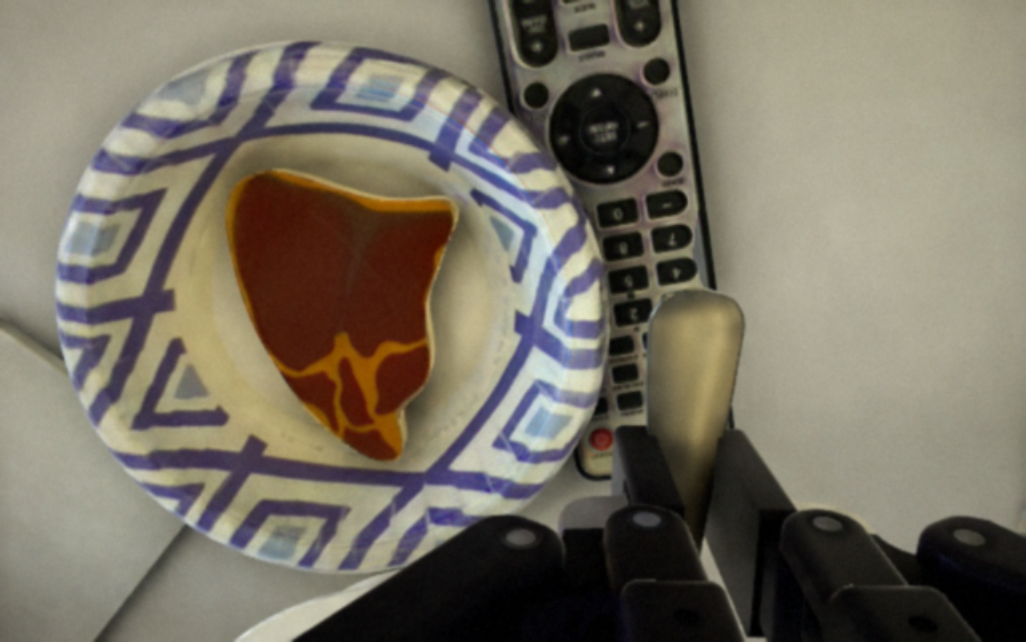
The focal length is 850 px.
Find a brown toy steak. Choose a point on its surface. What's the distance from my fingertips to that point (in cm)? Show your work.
Where the fingertips would meet: pixel (675, 471), depth ≈ 16.8 cm
Brown toy steak: pixel (329, 281), depth ≈ 24.8 cm
Ahead = object depth - fingertip depth = 24.8 - 16.8 = 8.0 cm
Right of the fingertips ≈ -8.6 cm
Down from the fingertips ≈ -4.1 cm
Straight-line distance = √(ahead² + right² + down²) = √(8.0² + (-8.6)² + (-4.1)²) = 12.4 cm
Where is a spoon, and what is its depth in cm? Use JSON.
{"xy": [714, 328], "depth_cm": 15.0}
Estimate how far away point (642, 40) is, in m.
0.226
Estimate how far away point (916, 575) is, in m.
0.119
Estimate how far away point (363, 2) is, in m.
0.247
